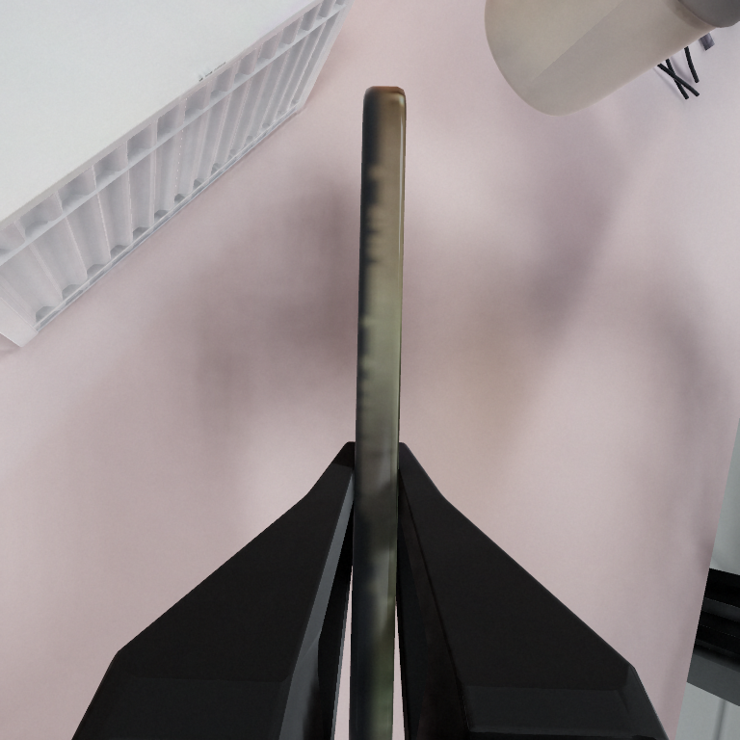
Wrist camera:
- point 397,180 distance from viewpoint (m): 0.093
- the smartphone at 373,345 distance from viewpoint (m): 0.092
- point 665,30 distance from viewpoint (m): 0.133
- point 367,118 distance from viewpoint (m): 0.093
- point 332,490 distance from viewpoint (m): 0.082
